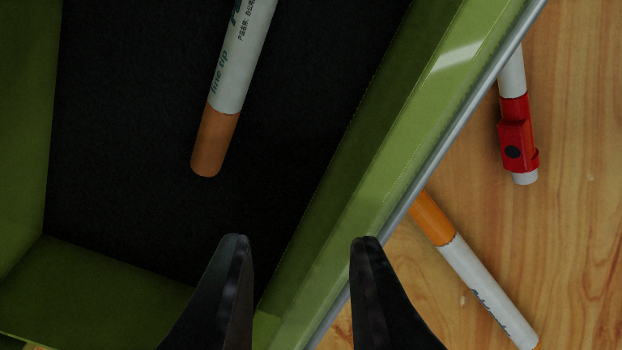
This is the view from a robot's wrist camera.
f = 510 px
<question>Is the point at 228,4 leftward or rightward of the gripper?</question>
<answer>left</answer>
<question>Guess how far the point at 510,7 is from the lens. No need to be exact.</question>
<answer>11 centimeters</answer>
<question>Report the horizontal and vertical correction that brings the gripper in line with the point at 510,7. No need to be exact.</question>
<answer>4 centimeters right and 7 centimeters up</answer>
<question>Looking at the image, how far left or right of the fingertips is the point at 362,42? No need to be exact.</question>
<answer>2 centimeters right</answer>
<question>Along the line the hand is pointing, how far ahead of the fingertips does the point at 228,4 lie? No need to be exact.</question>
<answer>8 centimeters</answer>
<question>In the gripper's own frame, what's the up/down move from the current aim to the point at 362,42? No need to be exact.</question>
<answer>4 centimeters up</answer>
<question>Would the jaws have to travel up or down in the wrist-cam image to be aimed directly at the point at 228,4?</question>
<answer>up</answer>
